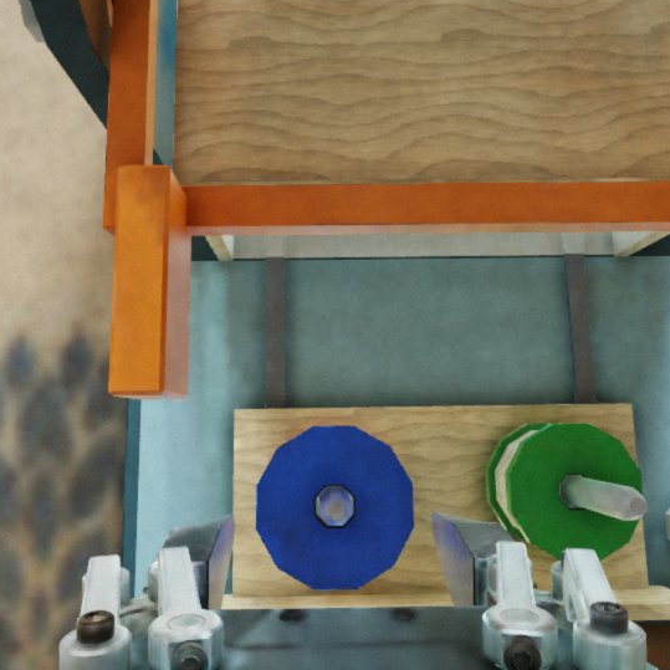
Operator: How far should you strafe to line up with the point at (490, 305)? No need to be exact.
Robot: right 3 inches
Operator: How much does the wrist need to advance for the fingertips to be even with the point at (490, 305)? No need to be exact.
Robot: roughly 3 inches
